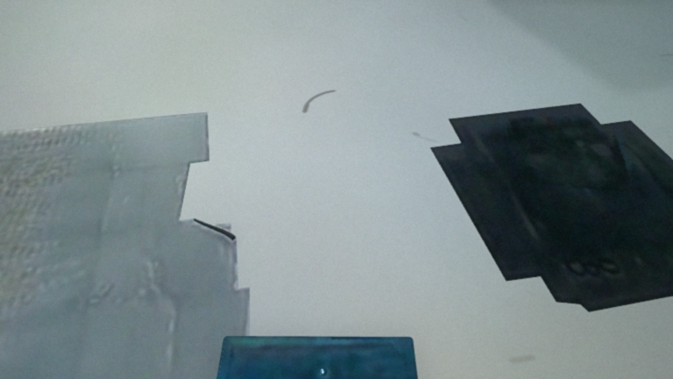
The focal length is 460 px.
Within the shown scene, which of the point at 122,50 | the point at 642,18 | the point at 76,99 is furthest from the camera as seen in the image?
the point at 642,18

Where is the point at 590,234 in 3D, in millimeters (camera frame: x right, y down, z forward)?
(135, 24, 244)

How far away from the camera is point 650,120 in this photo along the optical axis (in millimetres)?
314

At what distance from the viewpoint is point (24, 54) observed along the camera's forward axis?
358 millimetres

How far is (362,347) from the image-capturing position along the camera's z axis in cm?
13.8

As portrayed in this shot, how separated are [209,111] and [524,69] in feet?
0.784

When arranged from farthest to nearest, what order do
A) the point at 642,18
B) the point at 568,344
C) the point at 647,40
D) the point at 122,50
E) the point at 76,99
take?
1. the point at 642,18
2. the point at 647,40
3. the point at 122,50
4. the point at 76,99
5. the point at 568,344

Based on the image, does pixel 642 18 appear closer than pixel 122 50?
No

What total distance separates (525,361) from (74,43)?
0.391m

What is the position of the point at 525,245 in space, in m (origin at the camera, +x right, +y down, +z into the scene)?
(0.098, 0.029, 0.239)

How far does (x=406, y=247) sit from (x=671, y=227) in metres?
0.146

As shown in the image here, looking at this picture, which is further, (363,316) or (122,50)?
(122,50)

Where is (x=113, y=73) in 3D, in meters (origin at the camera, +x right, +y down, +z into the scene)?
(-0.166, -0.087, 0.343)

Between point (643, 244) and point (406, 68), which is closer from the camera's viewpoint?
point (643, 244)

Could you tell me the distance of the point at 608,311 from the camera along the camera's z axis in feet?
0.700

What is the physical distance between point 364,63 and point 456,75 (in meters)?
0.071

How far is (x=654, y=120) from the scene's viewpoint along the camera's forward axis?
1.030ft

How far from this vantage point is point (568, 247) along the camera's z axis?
0.238m

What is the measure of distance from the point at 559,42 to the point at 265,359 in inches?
14.51

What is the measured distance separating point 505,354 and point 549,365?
18mm

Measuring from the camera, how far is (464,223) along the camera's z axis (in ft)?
0.815

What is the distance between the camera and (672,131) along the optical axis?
306 mm

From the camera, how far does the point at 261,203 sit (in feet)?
0.840
